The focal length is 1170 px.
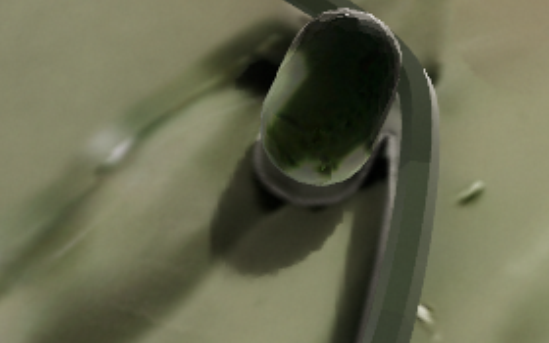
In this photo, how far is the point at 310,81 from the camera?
0.783ft

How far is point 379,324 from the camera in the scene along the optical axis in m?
0.20

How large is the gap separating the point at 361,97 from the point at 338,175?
0.056 feet

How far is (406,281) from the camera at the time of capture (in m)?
0.21

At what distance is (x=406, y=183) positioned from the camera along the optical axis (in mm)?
223

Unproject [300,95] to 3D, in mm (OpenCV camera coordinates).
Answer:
(5, -15, 238)

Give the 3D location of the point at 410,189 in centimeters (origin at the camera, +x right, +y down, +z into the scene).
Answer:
(2.6, 0.3, 22.2)

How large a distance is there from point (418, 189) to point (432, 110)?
2.4 centimetres

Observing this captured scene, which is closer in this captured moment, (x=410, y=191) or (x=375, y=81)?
(x=410, y=191)

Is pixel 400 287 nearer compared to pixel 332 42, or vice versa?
pixel 400 287

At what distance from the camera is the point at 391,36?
0.25 meters

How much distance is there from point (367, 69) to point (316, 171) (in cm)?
2.4

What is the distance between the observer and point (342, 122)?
236mm

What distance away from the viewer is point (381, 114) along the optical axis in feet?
0.80

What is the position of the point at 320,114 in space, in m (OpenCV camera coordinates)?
(0.009, -0.011, 0.235)

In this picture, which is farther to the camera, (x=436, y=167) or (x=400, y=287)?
(x=436, y=167)

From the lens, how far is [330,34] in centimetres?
24.4

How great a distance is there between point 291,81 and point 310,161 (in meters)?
0.02

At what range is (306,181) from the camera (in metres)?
0.24
